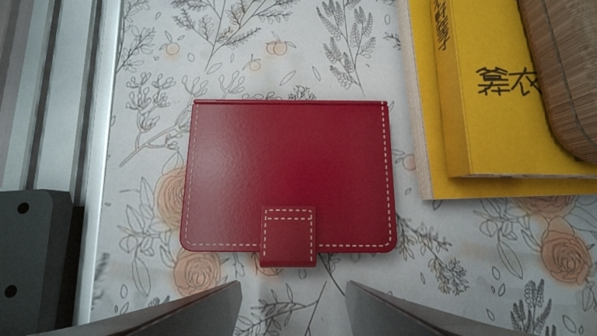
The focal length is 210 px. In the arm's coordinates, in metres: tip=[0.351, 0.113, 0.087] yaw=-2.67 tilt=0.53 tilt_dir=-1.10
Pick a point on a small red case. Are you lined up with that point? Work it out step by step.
Small red case: pixel (289, 165)
Spot straight below the gripper: (294, 275)
Gap right in the picture ≈ -0.002 m
Gap up in the picture ≈ 0.057 m
Picture right, in the arm's axes = (cos(yaw), sin(yaw)) = (cos(-2.67), sin(-2.67)) = (-0.891, -0.454)
Picture up, in the arm's axes = (-sin(yaw), cos(yaw)) = (0.454, -0.891)
Move = gap right × picture right + gap up × picture up = -0.002 × (-0.891, -0.454) + 0.057 × (0.454, -0.891) = (0.028, -0.050) m
Target = tip + move = (0.351, 0.113) + (0.028, -0.050) = (0.379, 0.063) m
Length of the move = √(0.028² + (-0.050)²) = 0.057 m
Lined up (within 0.02 m)? 0.057 ≥ 0.02, so no
